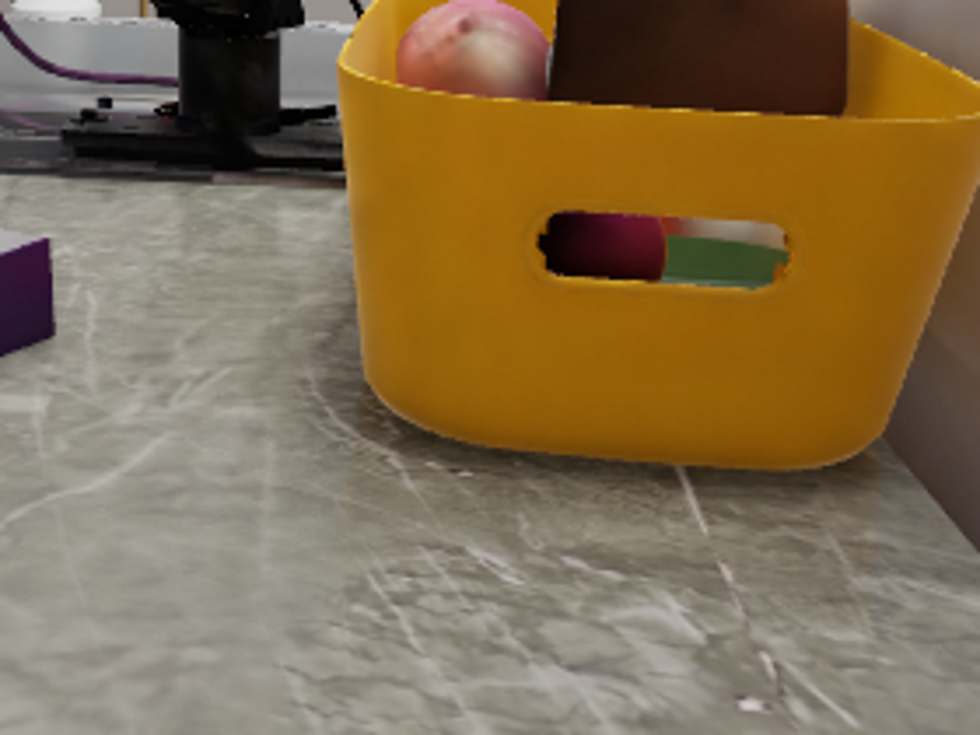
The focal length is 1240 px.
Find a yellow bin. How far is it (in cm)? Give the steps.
Location: (439, 173)
Opposite edges: (347, 192), (944, 266)
Span in the image = √((944 − 347)² + (266 − 192)²) = 602 px
Physical span ≈ 18.0 cm
Distance from the camera = focal length × physical span / span in the image = 1240 × 18.0 / 602 = 37.1 cm
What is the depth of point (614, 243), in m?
0.373
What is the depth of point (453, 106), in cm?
35.3
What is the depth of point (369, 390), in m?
0.447
